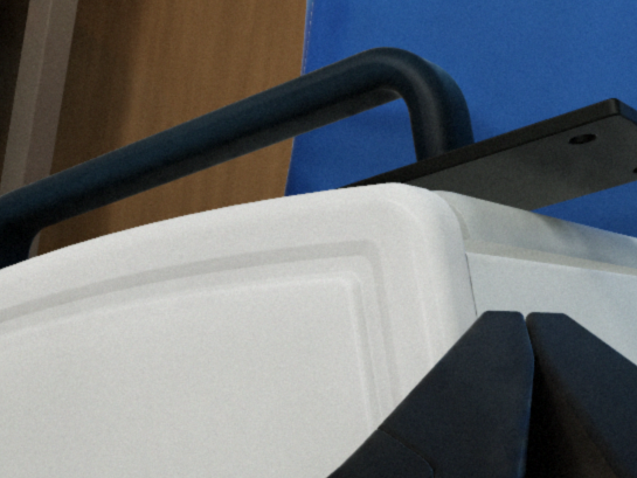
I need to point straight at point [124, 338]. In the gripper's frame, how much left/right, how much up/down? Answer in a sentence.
To center point [124, 338] on the tool axis, the gripper moves 5.7 centimeters to the left and 2.2 centimeters down.
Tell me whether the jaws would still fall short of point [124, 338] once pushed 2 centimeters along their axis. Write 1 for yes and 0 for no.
1
